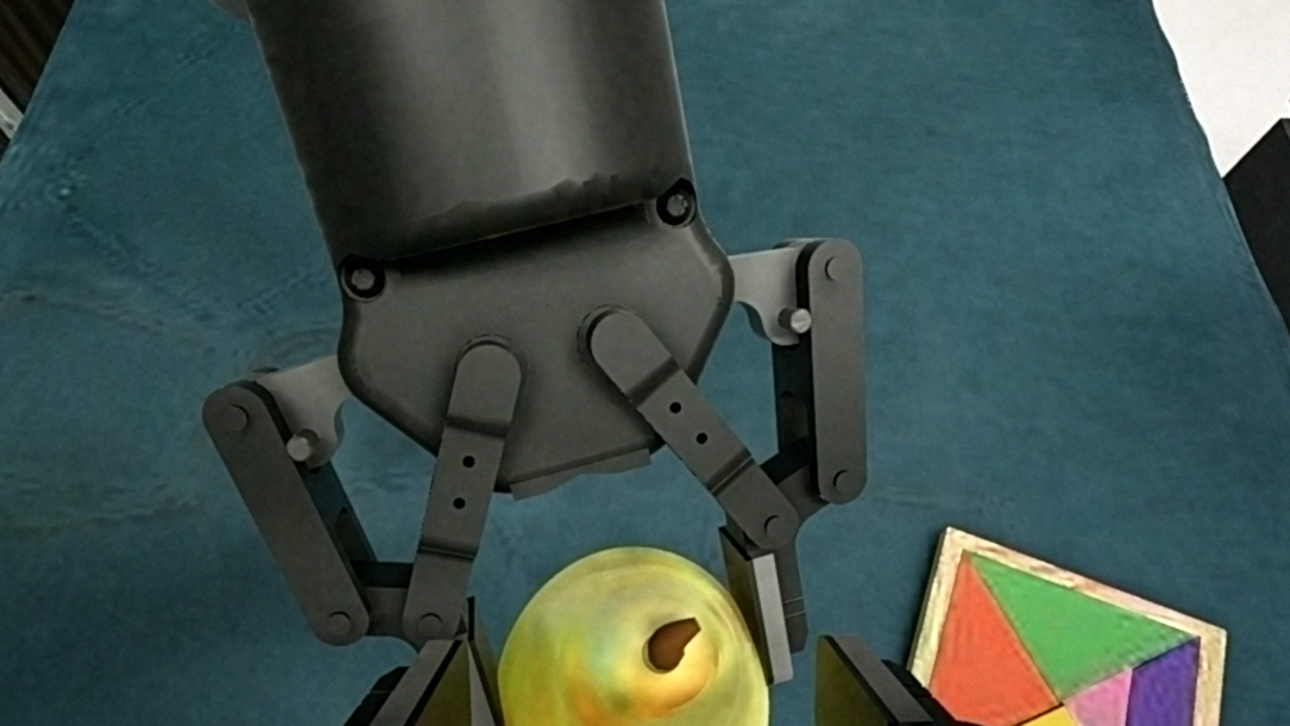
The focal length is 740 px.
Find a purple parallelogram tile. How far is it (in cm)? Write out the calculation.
Pixel: (1161, 715)
Edge pixels: (1128, 694), (1194, 699)
Apparent span = sqrt((1194 - 1128)**2 + (699 - 694)**2) = 66 px
Physical span ~ 2.7 cm
Depth = focal length * physical span / apparent span = 740 * 2.7 / 66 = 30.3 cm
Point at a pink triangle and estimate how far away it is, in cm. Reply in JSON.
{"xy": [1095, 709], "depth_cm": 30.3}
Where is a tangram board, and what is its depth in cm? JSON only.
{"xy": [923, 659], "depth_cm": 31.2}
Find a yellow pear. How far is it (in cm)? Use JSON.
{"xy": [649, 700], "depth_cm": 12.6}
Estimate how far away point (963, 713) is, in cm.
30.3
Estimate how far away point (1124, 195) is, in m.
0.43
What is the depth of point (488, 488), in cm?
15.1
